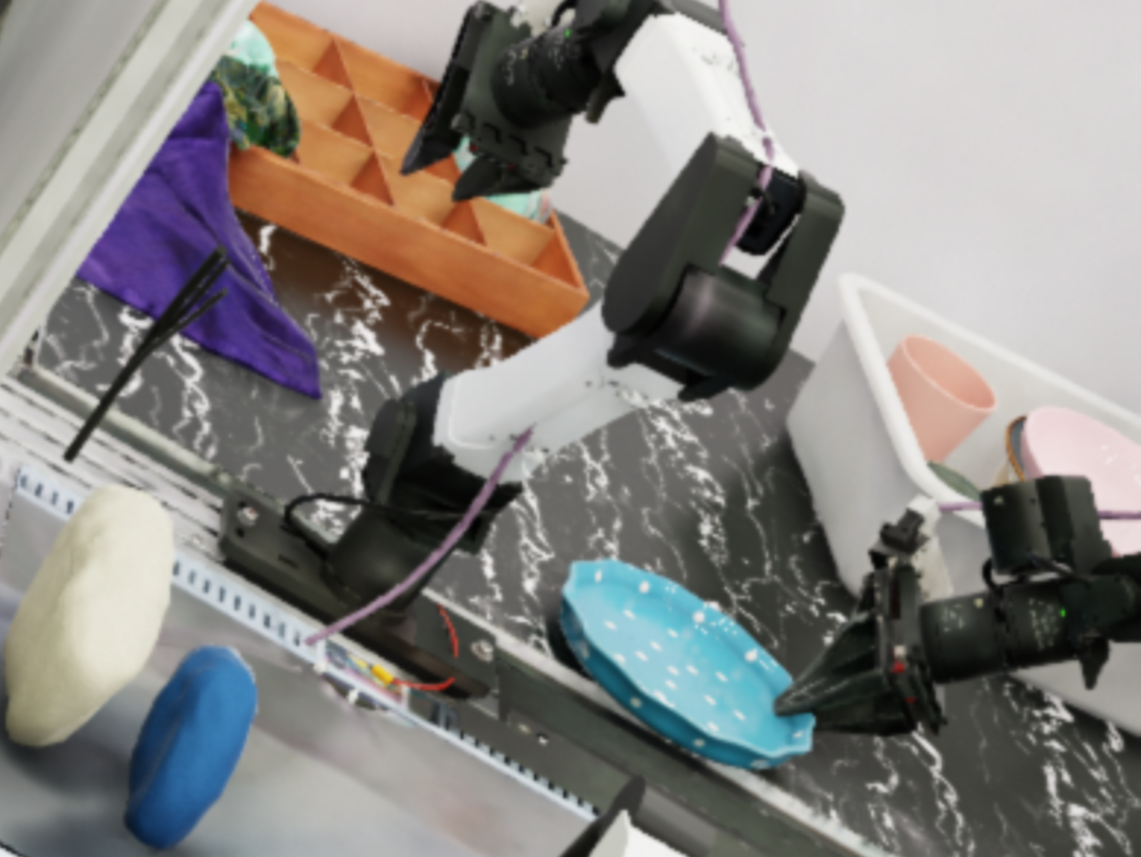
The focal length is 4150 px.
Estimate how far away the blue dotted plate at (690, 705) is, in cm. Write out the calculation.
True span ≈ 19.2 cm
Edge pixels: (563, 588), (806, 751)
Span in the image = √((806 − 563)² + (751 − 588)²) = 293 px
Depth = focal length × true span ÷ span in the image = 4150 × 19.2 ÷ 293 = 271.9 cm
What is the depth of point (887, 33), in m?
3.270
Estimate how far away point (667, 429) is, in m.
3.128
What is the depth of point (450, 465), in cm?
255.0
